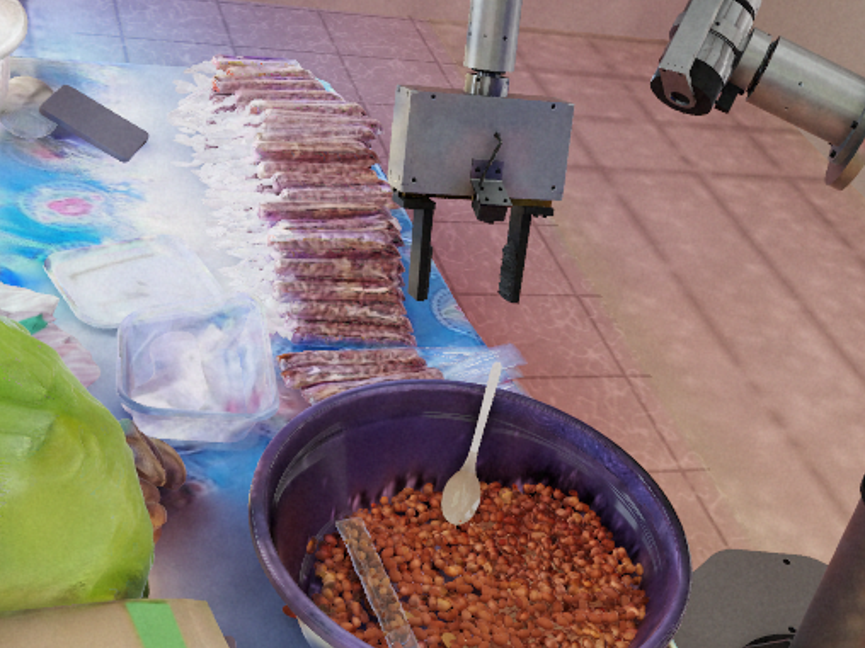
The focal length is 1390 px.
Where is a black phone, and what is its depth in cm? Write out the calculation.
Location: (79, 114)
Edges: (50, 97), (139, 150)
Size in the image = √((139 - 50)² + (150 - 97)²) = 104 px
Physical size ≈ 11.5 cm
Depth = focal length · physical size / size in the image = 1390 · 11.5 / 104 = 153.7 cm
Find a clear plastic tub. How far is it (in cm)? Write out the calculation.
Location: (239, 341)
Edges: (115, 386), (272, 360)
Size in the image = √((272 - 115)² + (386 - 360)²) = 159 px
Physical size ≈ 14.3 cm
Depth = focal length · physical size / size in the image = 1390 · 14.3 / 159 = 125.0 cm
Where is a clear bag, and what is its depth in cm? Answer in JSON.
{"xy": [363, 551], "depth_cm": 111.6}
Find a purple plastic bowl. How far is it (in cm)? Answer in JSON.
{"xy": [402, 427], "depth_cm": 119.9}
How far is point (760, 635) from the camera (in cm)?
204.0
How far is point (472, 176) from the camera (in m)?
1.136
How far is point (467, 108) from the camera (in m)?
1.123
